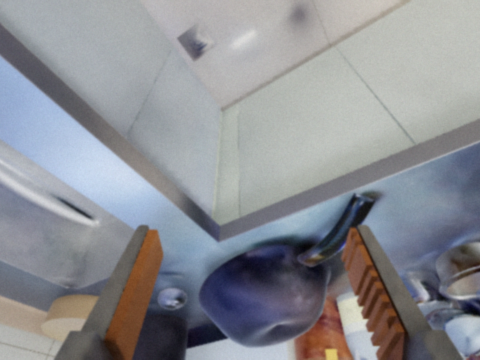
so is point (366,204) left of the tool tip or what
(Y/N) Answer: N
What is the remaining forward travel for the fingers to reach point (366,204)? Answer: The approach depth from the fingertips to point (366,204) is about 30.8 centimetres.
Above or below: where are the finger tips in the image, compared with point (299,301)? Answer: In the image, the finger tips are above point (299,301).
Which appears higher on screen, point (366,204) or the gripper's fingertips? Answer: Point (366,204) is higher in the photo.
